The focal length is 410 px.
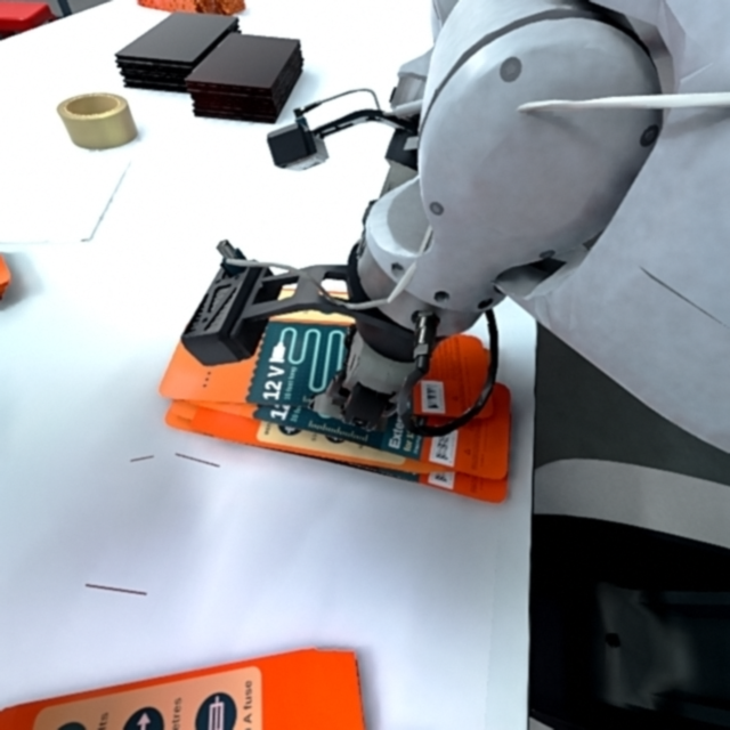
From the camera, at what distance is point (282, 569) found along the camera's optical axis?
30.2 cm

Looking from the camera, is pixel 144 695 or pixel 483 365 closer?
pixel 144 695

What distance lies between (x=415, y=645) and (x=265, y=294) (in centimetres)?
25.3

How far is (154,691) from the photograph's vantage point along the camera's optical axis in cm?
24.7

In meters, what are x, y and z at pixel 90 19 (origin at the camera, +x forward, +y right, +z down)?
(1.052, -0.703, -0.885)

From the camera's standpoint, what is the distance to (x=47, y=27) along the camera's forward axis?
99.7 cm

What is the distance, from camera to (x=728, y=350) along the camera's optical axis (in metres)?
0.103

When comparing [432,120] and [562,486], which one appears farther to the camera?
[562,486]

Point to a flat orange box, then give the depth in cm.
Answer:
(202, 421), 35.7 cm

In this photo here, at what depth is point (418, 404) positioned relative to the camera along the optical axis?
1.209 feet

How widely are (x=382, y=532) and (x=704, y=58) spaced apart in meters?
0.311

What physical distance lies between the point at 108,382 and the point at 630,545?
80.9 centimetres

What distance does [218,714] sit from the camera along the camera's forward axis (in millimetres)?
243

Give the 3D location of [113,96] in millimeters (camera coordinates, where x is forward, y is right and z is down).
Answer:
(672, -412, -440)

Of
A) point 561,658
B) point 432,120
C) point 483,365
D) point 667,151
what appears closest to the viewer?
point 667,151

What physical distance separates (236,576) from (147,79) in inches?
36.18

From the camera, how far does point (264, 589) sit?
0.963ft

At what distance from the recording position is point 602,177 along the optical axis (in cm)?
12.1

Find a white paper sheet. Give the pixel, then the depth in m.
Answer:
(38, 189), 0.577 m
